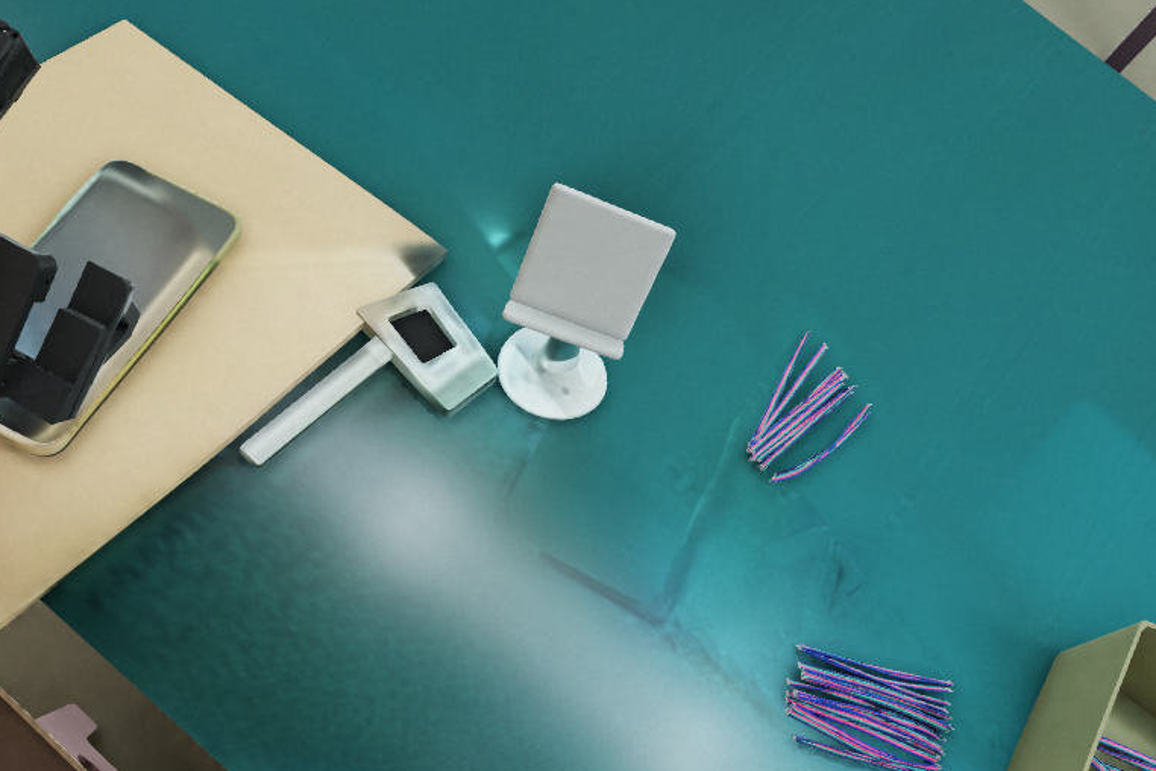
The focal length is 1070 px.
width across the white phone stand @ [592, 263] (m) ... 0.069
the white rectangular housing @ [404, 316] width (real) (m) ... 0.050
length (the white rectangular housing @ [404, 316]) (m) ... 0.082
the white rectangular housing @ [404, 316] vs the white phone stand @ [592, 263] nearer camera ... white phone stand
